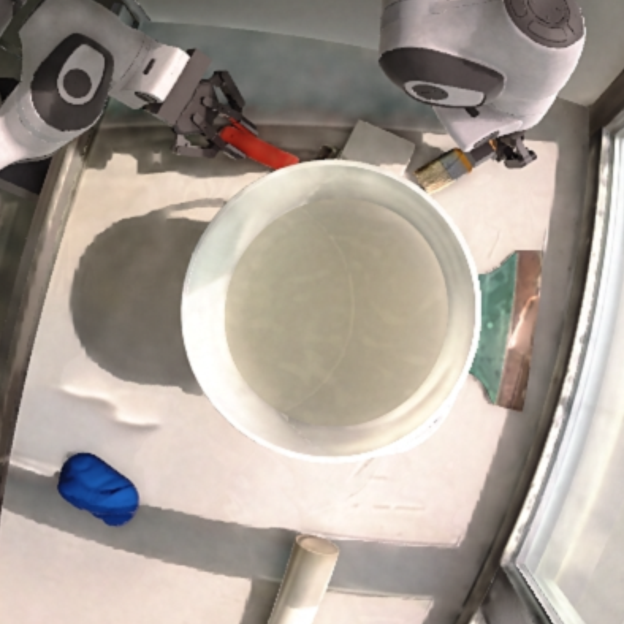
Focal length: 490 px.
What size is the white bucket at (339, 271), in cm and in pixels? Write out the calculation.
Actual span ≈ 25.1 cm
Edges: (331, 160), (331, 462)
Apparent span = 462 − 160 = 302 px
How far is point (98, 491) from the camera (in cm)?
64.1
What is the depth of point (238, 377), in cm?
47.8
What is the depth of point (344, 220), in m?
0.481
